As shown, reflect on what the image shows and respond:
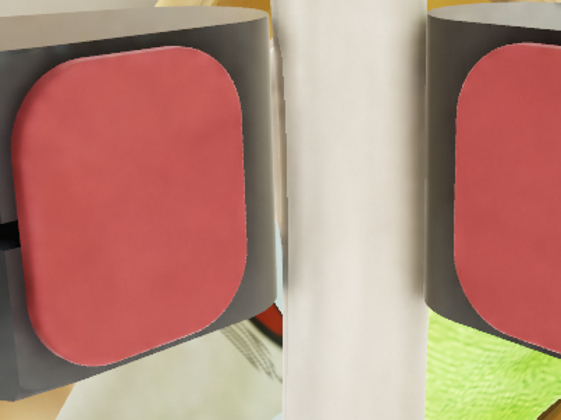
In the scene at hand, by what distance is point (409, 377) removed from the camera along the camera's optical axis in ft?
0.488

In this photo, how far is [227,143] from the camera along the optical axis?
0.428 feet

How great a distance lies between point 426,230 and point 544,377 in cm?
12.3

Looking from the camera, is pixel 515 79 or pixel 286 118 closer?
pixel 515 79

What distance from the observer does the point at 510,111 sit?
122 mm

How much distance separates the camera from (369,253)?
0.140 meters

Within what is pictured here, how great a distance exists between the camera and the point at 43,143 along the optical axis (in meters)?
0.113

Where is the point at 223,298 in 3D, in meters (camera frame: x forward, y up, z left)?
(0.134, -0.011, 0.007)

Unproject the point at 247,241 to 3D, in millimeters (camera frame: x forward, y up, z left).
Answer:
(139, -4, 4)

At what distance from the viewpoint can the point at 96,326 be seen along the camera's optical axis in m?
0.122

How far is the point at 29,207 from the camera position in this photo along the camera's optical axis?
0.113m

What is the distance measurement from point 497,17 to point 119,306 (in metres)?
0.056

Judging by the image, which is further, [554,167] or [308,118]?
[308,118]

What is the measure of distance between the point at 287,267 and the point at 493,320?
3.1cm

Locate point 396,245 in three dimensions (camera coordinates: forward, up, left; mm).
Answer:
(140, -5, -15)

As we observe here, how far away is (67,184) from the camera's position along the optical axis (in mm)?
116

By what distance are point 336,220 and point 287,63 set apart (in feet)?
0.069

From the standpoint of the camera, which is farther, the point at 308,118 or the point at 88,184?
the point at 308,118

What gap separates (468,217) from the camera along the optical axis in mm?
130

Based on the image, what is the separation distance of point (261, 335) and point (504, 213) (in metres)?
0.116

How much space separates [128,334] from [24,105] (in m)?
0.029
